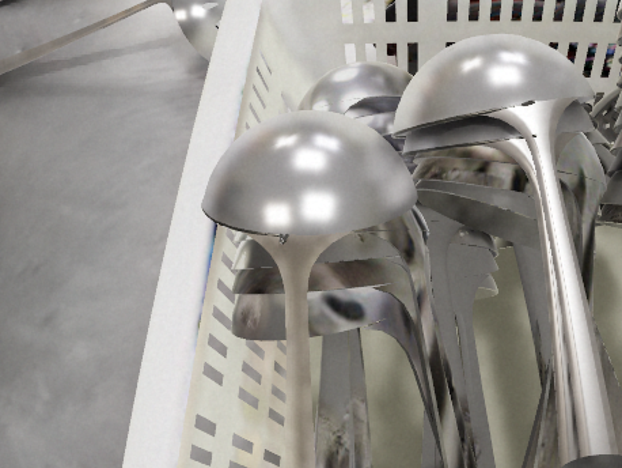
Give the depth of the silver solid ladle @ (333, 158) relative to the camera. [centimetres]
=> 18.5 centimetres
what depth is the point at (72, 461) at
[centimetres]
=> 30.2 centimetres
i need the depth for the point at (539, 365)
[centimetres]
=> 23.9 centimetres
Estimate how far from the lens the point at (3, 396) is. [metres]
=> 0.323 metres
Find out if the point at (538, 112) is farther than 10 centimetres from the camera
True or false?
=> true
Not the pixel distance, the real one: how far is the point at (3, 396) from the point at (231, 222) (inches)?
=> 8.8 inches
